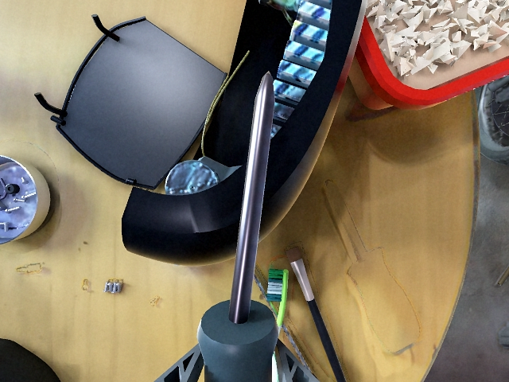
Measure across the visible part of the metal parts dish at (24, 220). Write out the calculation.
Actual span: about 7.4 cm
Edges: (25, 162), (25, 236)
Apparent span = 236 - 162 = 74 px
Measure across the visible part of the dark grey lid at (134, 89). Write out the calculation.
Actual span: about 15.5 cm
Edges: (85, 158), (172, 37)
Apparent span = sqrt((172 - 85)^2 + (158 - 37)^2) = 149 px
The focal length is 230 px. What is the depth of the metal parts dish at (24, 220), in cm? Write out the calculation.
Distance = focal length * actual span / apparent span = 230 * 7.4 / 74 = 23.0 cm
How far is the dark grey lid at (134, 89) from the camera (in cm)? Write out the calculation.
Distance = focal length * actual span / apparent span = 230 * 15.5 / 149 = 23.9 cm
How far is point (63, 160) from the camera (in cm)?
24.2
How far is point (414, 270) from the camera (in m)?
0.246
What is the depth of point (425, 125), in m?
0.249
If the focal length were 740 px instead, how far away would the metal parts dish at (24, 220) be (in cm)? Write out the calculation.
Distance = focal length * actual span / apparent span = 740 * 7.4 / 74 = 74.0 cm
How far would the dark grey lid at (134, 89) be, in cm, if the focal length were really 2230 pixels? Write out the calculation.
Distance = focal length * actual span / apparent span = 2230 * 15.5 / 149 = 232.0 cm
